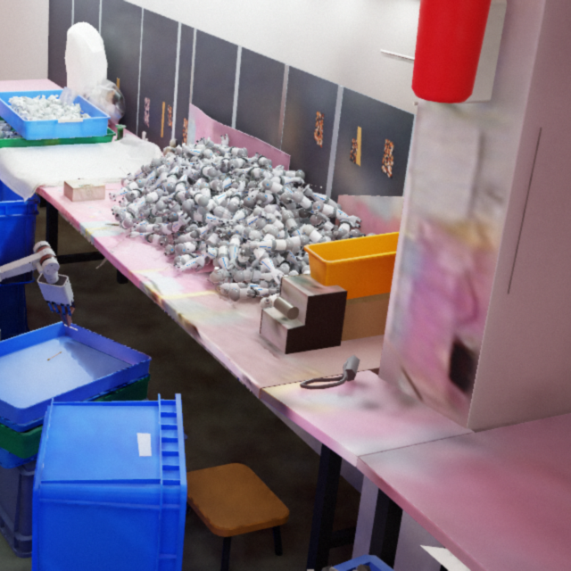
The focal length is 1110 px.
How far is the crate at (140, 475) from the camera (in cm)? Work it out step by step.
Real size ≈ 34.0 cm
Opposite edges: (35, 482), (186, 482)
Size in the image = 186 - 35 = 151 px
Distance from the camera = focal length * real size / size in the image = 1110 * 34.0 / 151 = 249.9 cm
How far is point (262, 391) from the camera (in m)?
2.640
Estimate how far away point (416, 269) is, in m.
2.533
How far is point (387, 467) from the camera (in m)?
2.261
